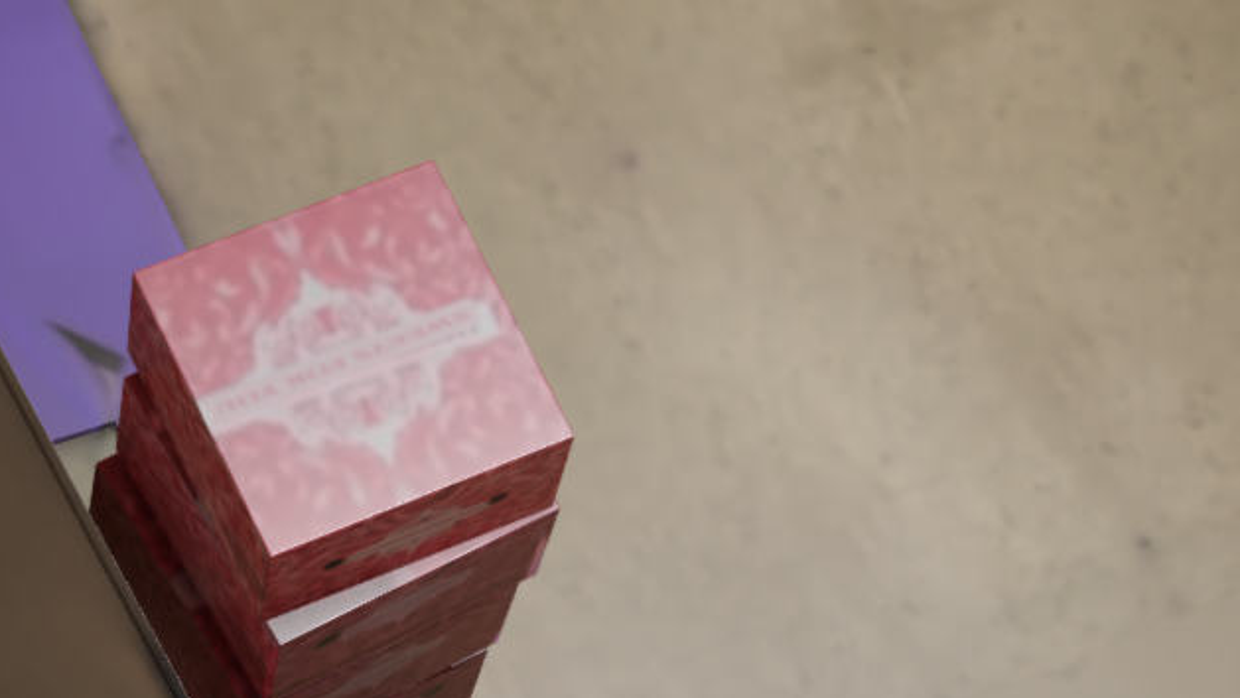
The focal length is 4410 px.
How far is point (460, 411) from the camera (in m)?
1.843
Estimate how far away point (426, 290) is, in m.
1.862
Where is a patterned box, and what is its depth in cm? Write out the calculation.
Position in the image: (393, 340)
Endpoints: (280, 217), (418, 559)
Span in the image = √((418 - 280)² + (559 - 217)²) = 369 px
Real span ≈ 15.7 cm
Depth = focal length · real span / span in the image = 4410 · 15.7 / 369 = 187.6 cm
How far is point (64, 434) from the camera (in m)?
2.402
